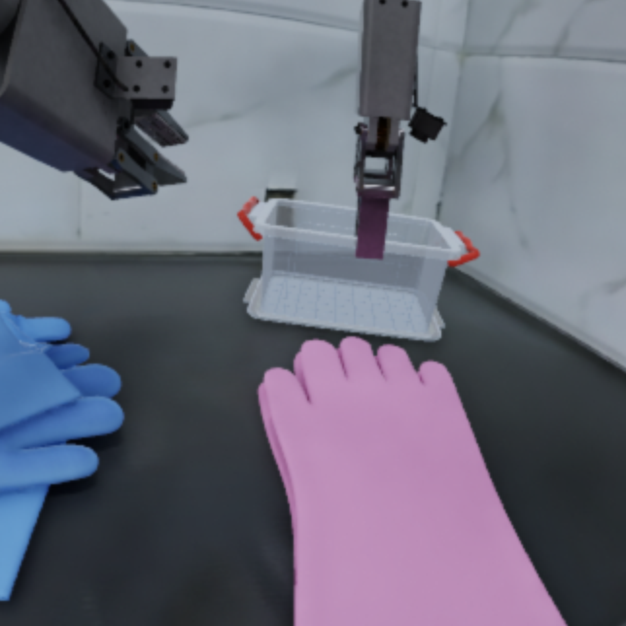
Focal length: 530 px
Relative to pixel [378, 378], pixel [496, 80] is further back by 8.5 inches.
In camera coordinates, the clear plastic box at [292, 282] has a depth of 19.4 inches.
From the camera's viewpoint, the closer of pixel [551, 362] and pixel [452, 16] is pixel [551, 362].
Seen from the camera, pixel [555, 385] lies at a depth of 17.7 inches.
